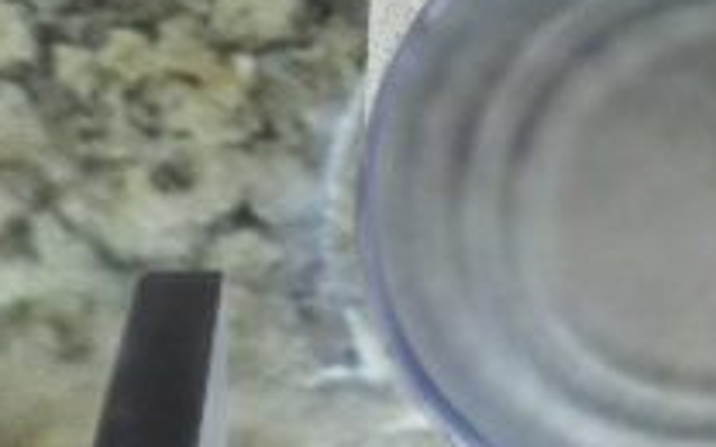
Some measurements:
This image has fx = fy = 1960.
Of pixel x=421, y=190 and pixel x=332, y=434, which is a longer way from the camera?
pixel x=332, y=434

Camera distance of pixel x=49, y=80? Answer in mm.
302 millimeters

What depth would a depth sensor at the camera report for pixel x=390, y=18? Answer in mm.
200 millimeters

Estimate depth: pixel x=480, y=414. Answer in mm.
201 millimeters

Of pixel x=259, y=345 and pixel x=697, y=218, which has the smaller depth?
pixel x=697, y=218

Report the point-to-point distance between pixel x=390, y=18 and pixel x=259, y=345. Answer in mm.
128 millimeters

